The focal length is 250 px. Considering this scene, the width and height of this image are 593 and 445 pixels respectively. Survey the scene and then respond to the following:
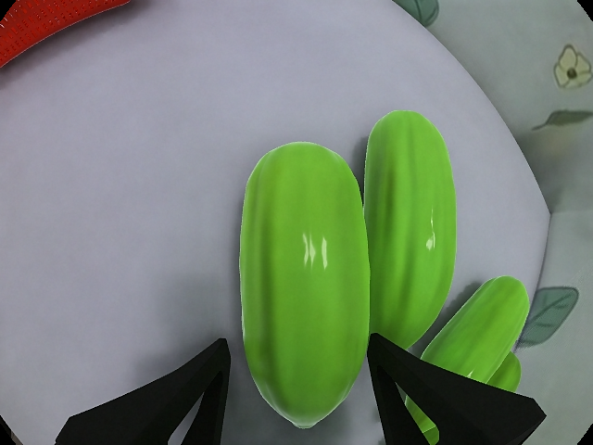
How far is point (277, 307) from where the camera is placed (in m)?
0.073

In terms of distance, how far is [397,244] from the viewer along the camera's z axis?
0.313ft

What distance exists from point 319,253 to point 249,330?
3.7 centimetres

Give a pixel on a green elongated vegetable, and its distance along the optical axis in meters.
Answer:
(474, 358), 0.091 meters

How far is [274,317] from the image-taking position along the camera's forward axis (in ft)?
0.237

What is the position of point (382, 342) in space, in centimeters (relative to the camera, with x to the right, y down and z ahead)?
(3.3, 4.7, 8.4)

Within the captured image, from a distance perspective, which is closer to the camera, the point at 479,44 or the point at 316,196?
the point at 316,196

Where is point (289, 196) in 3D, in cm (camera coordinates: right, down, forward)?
(-0.2, -0.8, 7.9)

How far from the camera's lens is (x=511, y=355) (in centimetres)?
10.8

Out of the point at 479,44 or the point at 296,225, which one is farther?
the point at 479,44

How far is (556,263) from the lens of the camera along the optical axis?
0.179 meters

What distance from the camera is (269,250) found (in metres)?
0.077

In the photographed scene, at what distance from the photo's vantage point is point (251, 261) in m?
0.082

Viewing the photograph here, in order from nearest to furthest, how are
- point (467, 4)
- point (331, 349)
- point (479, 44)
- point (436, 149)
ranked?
point (331, 349) → point (436, 149) → point (467, 4) → point (479, 44)

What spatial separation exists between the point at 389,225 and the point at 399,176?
0.073ft

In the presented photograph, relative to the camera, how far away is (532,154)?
0.237 m

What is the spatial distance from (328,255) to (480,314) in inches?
4.42

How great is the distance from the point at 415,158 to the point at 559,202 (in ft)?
1.192
